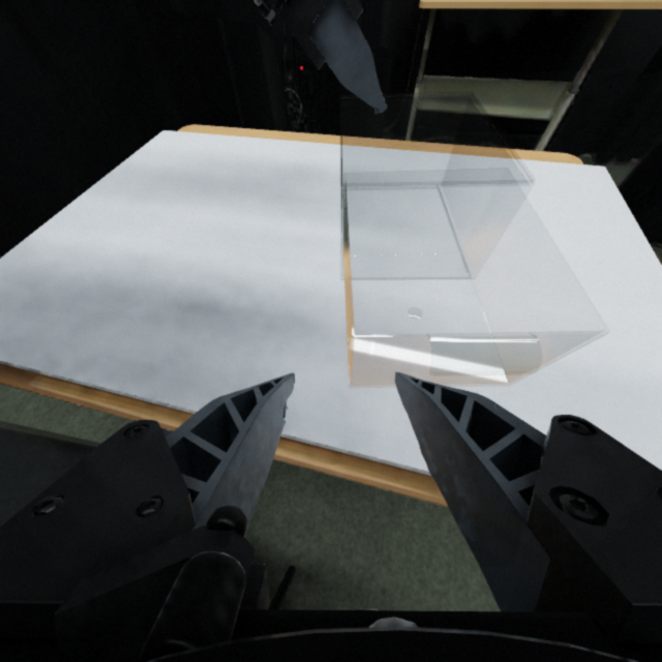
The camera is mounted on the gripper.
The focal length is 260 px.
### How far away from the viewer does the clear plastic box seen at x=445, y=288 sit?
284 millimeters.

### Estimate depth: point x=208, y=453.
59 millimeters.

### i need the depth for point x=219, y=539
23 millimeters.

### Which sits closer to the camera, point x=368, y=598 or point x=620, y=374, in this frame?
Point x=620, y=374.

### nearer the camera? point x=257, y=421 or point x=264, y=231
Point x=257, y=421.

